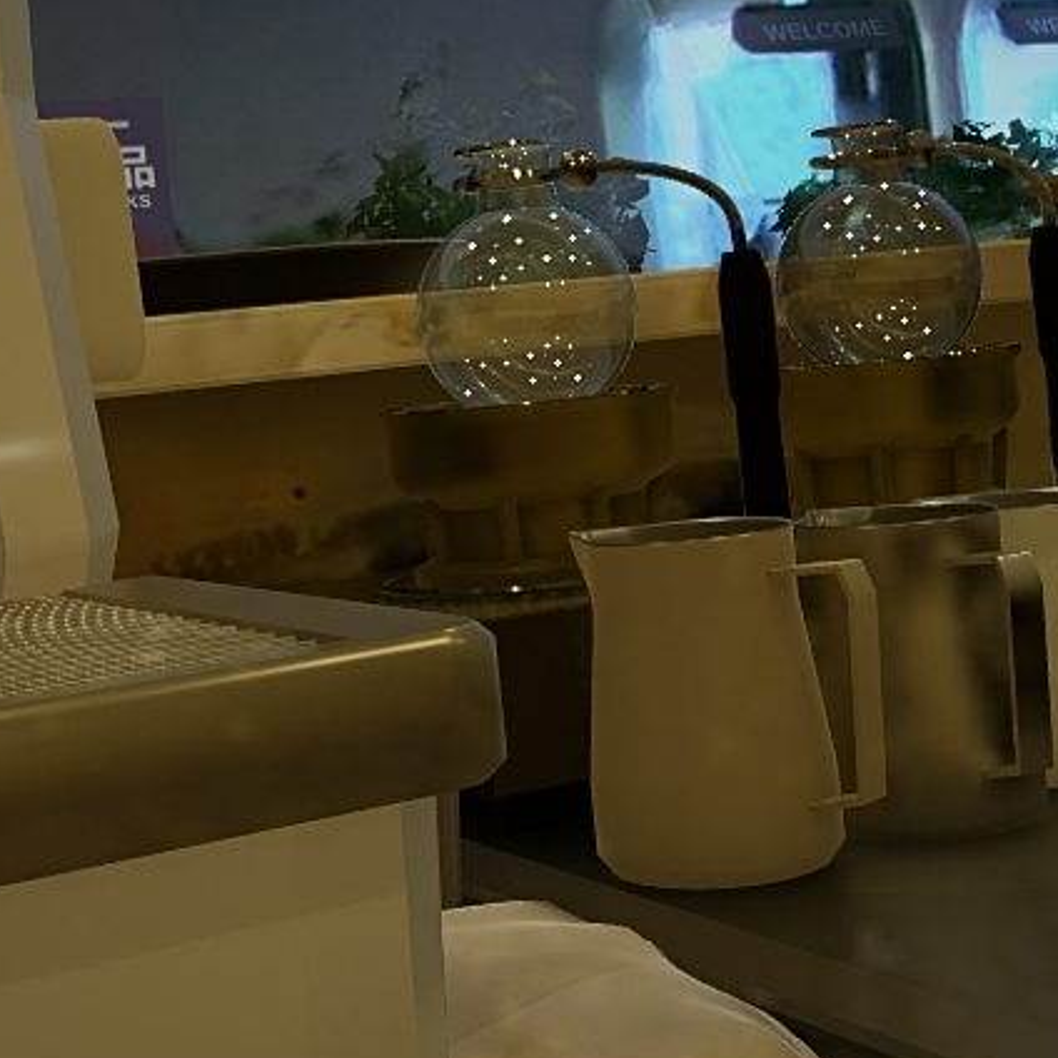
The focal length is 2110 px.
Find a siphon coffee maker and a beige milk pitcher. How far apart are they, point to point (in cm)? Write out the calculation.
Siphon coffee maker: at (565, 313), depth ~ 86.7 cm
Beige milk pitcher: at (744, 749), depth ~ 69.1 cm
Offset across the image ~ 15.1 cm
Depth offset = 86.7 - 69.1 = 17.6 cm
Distance = sqrt(offset across the image**2 + depth offset**2) = sqrt(15.1**2 + 17.6**2) = 23.2 cm
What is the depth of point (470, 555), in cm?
88.2
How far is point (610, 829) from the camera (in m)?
0.714
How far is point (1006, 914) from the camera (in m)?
0.632
